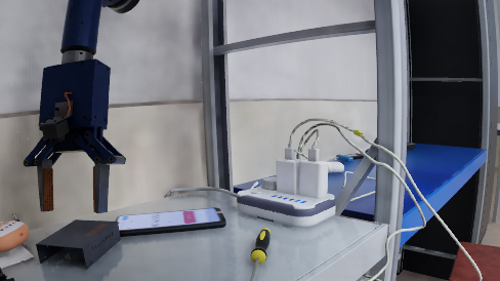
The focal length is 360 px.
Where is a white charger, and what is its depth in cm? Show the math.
Pixel: (287, 184)
Edge pixels: (285, 193), (290, 147)
Apparent size = √((290 - 285)² + (193 - 147)²) = 46 px
Real size ≈ 7.2 cm
Distance from the camera = focal length · real size / apparent size = 360 · 7.2 / 46 = 56.3 cm
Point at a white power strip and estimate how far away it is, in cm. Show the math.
Pixel: (273, 204)
Edge pixels: (236, 201), (334, 213)
Apparent size = √((334 - 236)² + (213 - 201)²) = 99 px
Real size ≈ 15.4 cm
Distance from the camera = focal length · real size / apparent size = 360 · 15.4 / 99 = 56.0 cm
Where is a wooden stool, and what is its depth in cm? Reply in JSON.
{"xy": [499, 268], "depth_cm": 82.0}
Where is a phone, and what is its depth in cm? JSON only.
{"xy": [205, 215], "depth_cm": 52.0}
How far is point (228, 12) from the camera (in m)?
0.77
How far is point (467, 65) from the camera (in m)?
1.40
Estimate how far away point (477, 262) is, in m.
0.88
